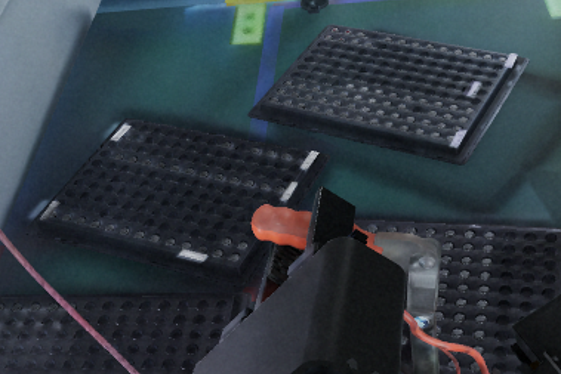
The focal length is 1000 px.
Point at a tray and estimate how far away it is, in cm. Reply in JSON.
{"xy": [382, 80], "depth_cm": 122.3}
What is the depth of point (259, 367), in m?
0.44
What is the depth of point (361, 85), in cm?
122.2
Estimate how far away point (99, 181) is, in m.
1.15
